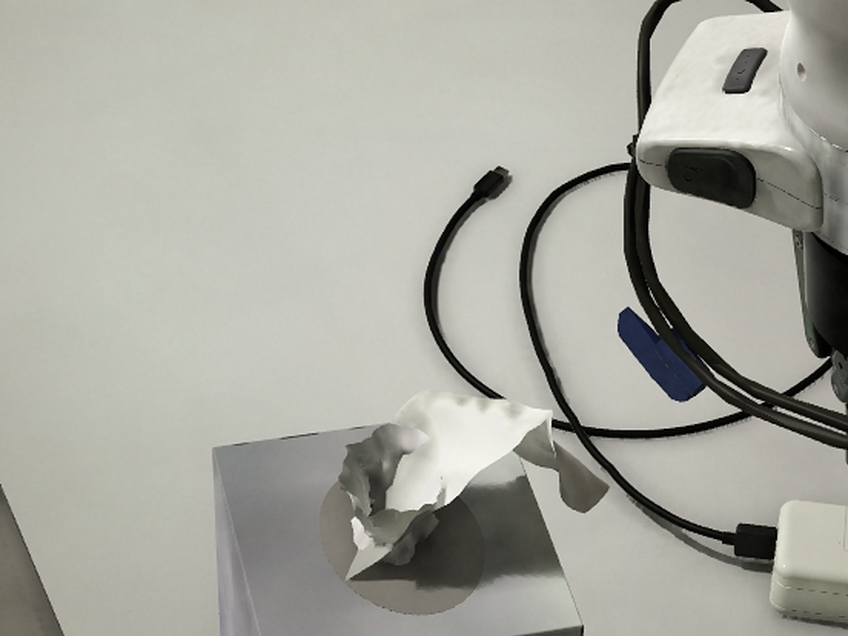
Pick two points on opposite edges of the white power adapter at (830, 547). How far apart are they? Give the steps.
Physical span ~ 5.0 cm
Endpoints: (822, 620), (836, 503)
Apparent span = sqrt((836 - 822)**2 + (620 - 503)**2) = 118 px
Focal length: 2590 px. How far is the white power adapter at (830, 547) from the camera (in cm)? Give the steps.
Depth = focal length * physical span / apparent span = 2590 * 5.0 / 118 = 109.7 cm
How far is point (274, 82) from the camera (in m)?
1.339
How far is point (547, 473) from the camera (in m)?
1.123
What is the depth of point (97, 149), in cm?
128.5
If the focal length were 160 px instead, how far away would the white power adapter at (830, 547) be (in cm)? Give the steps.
Depth = focal length * physical span / apparent span = 160 * 5.0 / 118 = 6.8 cm
